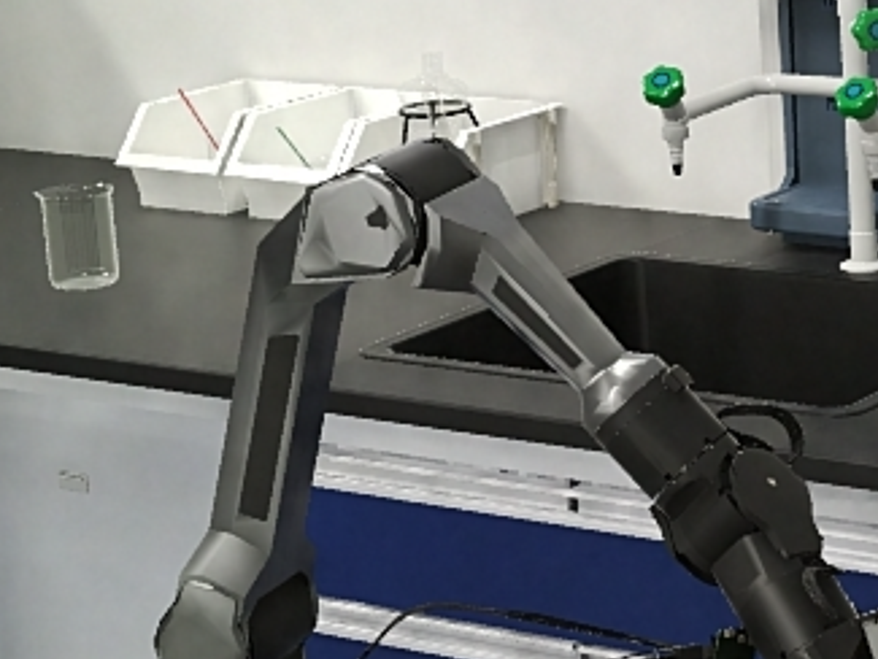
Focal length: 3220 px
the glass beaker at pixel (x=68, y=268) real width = 0.07 metres.
